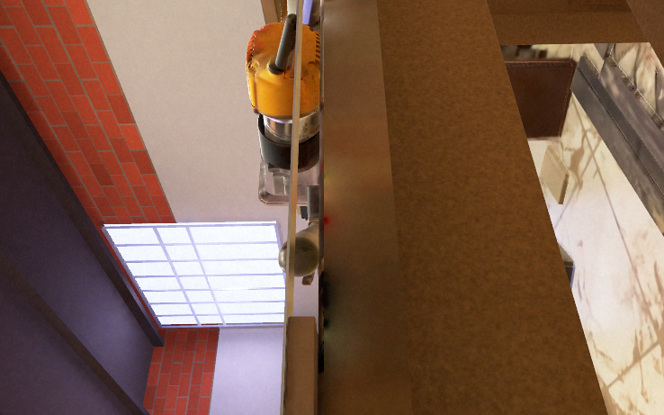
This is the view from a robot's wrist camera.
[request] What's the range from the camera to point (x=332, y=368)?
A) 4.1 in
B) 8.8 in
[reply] B
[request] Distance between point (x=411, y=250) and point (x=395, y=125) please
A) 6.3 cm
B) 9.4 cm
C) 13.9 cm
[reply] B
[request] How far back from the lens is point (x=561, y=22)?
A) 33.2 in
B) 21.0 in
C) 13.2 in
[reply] A
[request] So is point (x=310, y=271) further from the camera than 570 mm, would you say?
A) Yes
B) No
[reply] B
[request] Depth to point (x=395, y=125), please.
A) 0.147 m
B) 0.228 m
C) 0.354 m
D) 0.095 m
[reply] C
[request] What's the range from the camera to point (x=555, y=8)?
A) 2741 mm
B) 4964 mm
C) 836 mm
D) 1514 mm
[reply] C
